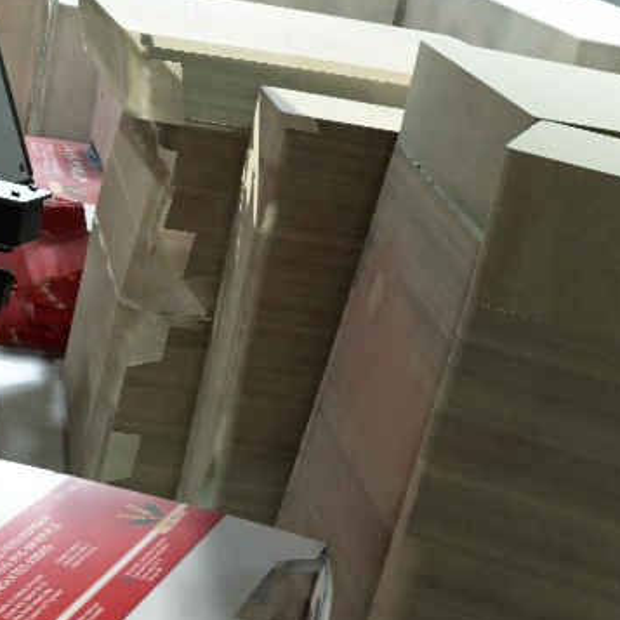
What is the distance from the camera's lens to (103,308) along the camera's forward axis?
1.066 m

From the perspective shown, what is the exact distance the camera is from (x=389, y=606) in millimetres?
643

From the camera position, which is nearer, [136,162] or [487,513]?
[487,513]

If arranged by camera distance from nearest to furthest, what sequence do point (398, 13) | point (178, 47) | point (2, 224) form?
1. point (2, 224)
2. point (178, 47)
3. point (398, 13)

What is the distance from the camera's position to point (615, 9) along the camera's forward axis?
5.269ft

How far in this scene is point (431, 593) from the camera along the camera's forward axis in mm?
637

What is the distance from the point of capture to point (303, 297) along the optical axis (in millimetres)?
940

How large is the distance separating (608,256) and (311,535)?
1.130ft

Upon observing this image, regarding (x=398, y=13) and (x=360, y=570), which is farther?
(x=398, y=13)

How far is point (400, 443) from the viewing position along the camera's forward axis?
30.14 inches

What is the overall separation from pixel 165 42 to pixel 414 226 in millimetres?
236

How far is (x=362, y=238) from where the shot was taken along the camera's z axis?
0.933m

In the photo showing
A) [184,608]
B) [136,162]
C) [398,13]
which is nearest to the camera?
[184,608]

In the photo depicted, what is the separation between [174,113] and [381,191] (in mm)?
144

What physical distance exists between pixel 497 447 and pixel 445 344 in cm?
11.6

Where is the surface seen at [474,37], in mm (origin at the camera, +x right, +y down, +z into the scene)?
(148, -244, 1445)

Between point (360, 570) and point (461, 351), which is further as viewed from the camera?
point (360, 570)

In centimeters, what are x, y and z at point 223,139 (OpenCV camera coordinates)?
(-5.3, -10.4, 98.1)

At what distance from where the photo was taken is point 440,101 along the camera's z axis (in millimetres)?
831

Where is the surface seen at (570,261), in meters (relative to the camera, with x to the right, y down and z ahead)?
(0.097, -0.018, 0.599)

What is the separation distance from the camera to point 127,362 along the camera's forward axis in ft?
3.344

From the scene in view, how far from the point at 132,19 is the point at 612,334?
507 mm

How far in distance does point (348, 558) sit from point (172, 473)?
0.893 feet
